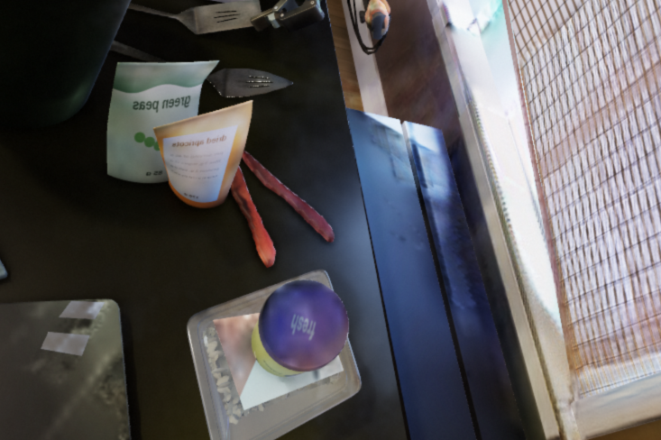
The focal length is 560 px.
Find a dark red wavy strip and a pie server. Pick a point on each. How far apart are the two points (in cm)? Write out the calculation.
Dark red wavy strip: pixel (320, 224), depth ≈ 78.4 cm
Pie server: pixel (228, 81), depth ≈ 81.8 cm
Difference across the image ≈ 25.2 cm
Depth difference = 81.8 - 78.4 = 3.4 cm
Distance = √(difference across the image² + depth difference²) = √(25.2² + 3.4²) = 25.4 cm
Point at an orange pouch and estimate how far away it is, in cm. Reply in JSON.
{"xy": [207, 156], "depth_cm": 61.0}
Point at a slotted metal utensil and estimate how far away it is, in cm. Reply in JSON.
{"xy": [199, 22], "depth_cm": 83.7}
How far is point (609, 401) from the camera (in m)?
1.11
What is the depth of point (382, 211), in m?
1.29
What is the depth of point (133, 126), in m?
0.60
